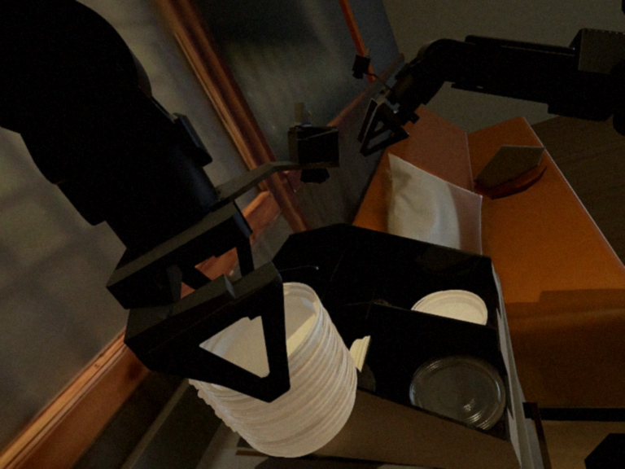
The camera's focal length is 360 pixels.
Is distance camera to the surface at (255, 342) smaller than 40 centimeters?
yes

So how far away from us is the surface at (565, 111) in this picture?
That's 54.2 centimeters.

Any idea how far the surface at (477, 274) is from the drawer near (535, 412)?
Roughly 17.2 centimeters in a straight line.

